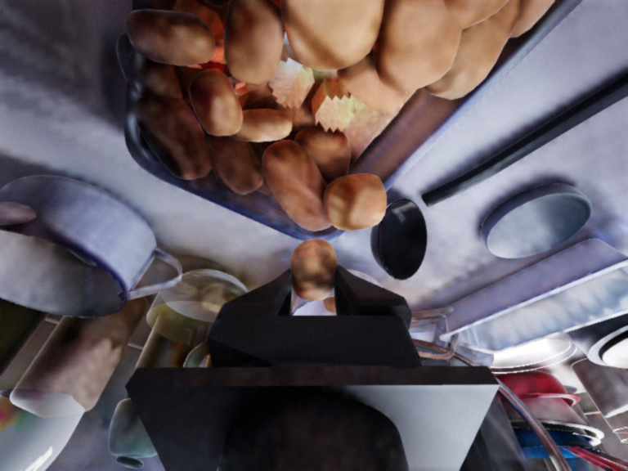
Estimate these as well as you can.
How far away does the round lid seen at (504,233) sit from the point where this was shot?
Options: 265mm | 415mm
265mm
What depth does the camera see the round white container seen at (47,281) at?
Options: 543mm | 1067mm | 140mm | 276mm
276mm
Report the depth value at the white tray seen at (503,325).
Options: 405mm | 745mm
405mm
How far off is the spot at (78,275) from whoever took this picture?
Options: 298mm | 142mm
298mm
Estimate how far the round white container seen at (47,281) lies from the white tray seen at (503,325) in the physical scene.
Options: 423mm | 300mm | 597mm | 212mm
597mm
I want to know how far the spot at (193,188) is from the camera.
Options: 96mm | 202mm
202mm
